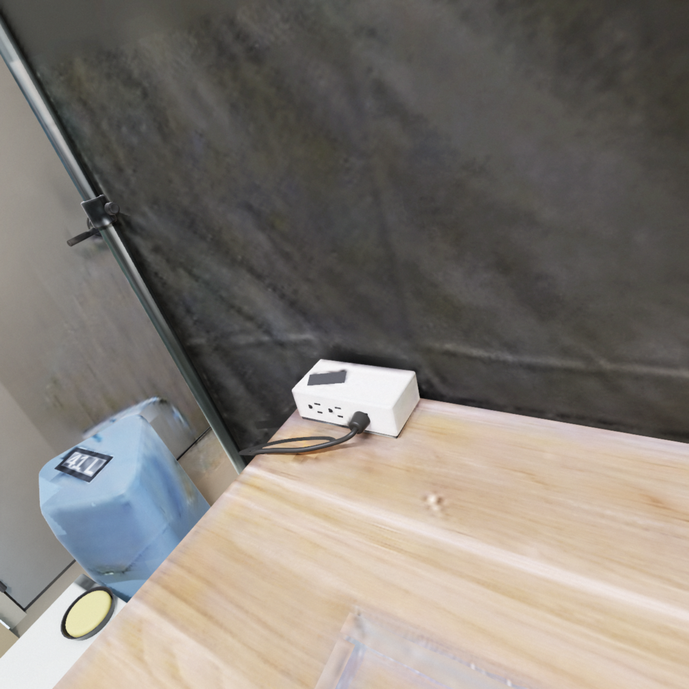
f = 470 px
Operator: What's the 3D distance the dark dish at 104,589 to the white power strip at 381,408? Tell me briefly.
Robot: Somewhere around 98.7 centimeters.
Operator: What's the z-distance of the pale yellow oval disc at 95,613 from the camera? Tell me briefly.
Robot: Depth: 104.7 centimeters.
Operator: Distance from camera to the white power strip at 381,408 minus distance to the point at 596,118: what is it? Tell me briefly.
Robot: 16.9 centimeters farther.
